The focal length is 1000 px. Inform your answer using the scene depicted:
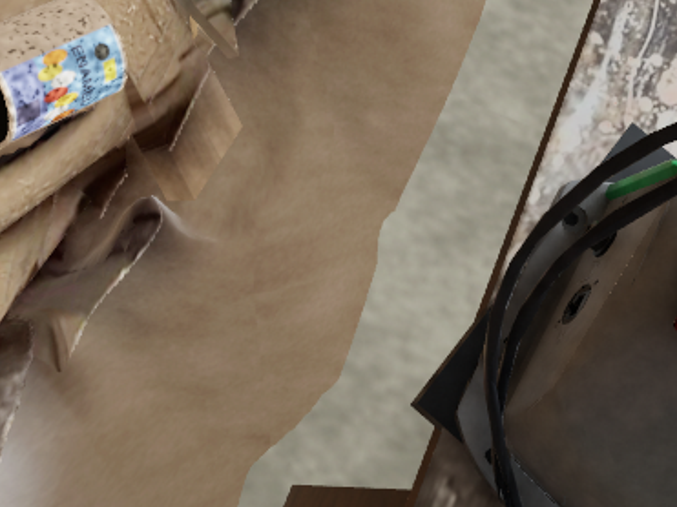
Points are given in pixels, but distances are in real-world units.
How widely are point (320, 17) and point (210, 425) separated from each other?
45.5 centimetres

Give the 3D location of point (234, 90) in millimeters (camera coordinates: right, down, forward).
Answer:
(-117, -184, 1116)

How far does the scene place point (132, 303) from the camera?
38.21 inches

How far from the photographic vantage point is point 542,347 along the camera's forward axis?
1.686 feet

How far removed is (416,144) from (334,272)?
0.639ft

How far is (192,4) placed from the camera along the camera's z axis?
1.012m

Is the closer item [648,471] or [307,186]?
[648,471]

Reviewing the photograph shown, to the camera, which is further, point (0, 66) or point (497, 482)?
point (0, 66)

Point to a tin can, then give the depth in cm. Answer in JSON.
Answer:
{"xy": [44, 79], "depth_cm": 83.9}

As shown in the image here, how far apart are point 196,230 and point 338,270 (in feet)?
0.675

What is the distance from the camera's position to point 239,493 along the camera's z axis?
1.155 m

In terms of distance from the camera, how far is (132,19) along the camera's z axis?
0.978 m

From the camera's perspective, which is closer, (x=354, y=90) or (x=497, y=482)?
(x=497, y=482)

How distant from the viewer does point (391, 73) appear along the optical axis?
1134mm

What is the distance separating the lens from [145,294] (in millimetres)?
969

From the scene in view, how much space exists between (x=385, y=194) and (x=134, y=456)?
1.513ft

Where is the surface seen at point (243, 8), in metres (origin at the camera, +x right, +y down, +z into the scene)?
(-0.102, -0.264, 1.061)

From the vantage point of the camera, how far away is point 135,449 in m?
1.004
